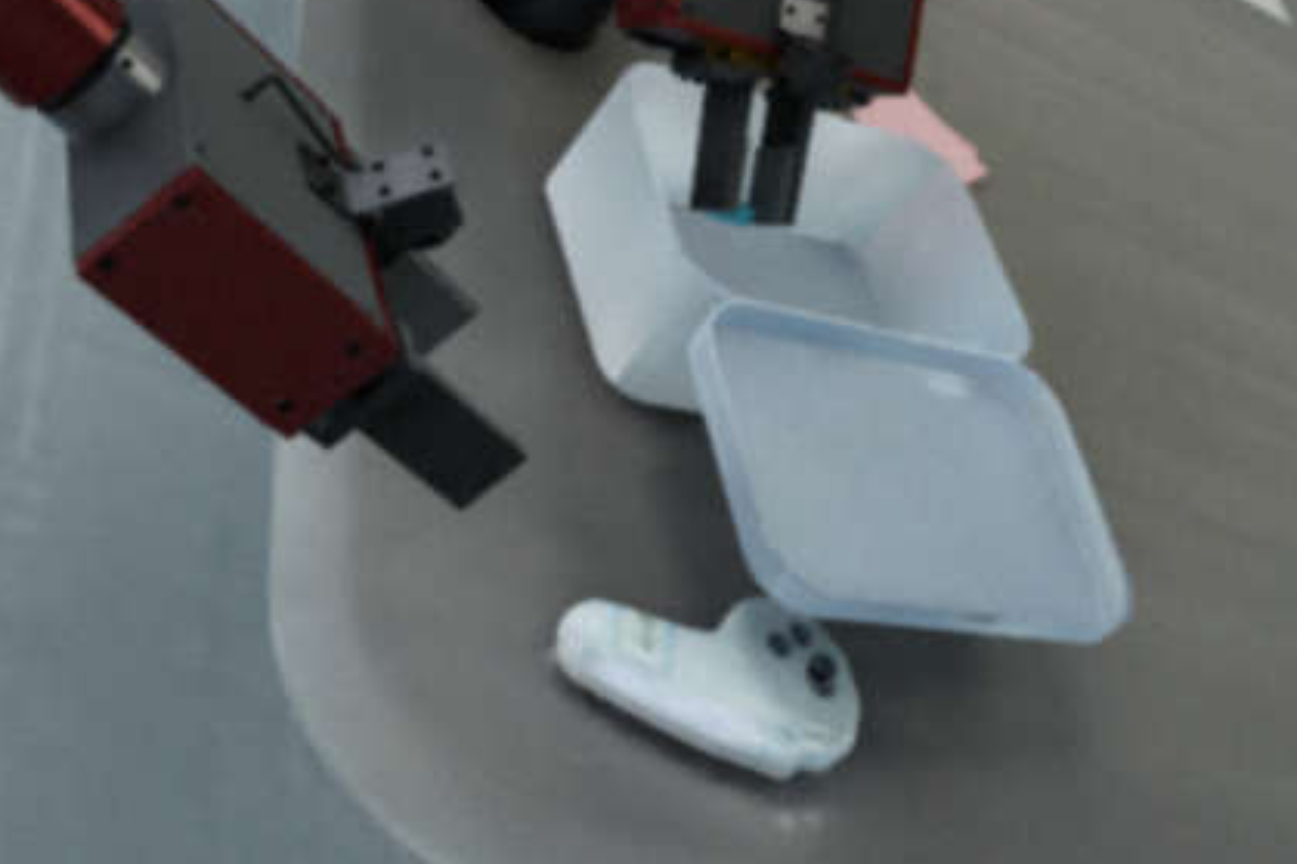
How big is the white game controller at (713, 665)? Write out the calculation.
Physical size: about 13.2 cm
Endpoints: (570, 611), (857, 719)
Size in pixels = sqrt((857 - 570)^2 + (719 - 611)^2) = 307 px
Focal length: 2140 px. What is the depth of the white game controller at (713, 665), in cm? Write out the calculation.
Depth = focal length * physical size / size in pixels = 2140 * 13.2 / 307 = 92.0 cm
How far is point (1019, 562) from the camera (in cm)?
99.9
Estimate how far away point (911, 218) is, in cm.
116.9
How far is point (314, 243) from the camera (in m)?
0.620
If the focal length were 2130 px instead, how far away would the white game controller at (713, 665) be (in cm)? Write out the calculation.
Depth = focal length * physical size / size in pixels = 2130 * 13.2 / 307 = 91.6 cm
